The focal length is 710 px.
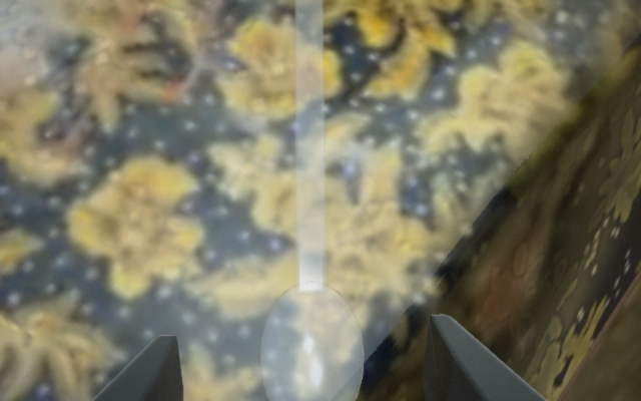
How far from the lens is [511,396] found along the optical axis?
0.266 feet

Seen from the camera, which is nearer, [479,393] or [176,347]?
[479,393]

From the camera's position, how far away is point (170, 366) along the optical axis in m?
0.105

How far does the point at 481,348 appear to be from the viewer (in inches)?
3.76

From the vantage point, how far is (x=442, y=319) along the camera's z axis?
0.107 m

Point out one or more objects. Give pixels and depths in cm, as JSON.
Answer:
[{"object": "clear plastic spoon", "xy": [295, 341], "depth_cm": 14.8}]

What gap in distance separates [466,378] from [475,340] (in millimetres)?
12

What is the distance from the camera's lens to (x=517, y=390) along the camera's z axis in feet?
0.271

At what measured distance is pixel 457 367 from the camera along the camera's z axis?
0.301ft

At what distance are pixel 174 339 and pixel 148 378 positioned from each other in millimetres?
15

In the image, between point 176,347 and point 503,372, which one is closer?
point 503,372

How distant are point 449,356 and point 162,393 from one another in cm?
4.0

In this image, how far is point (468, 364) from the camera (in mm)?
90

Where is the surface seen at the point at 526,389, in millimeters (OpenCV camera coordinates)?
(24, 22, 83)

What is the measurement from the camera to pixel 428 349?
0.112m

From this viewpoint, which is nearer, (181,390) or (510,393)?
(510,393)

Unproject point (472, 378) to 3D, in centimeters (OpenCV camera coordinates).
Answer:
(1.8, 2.2, 8.6)
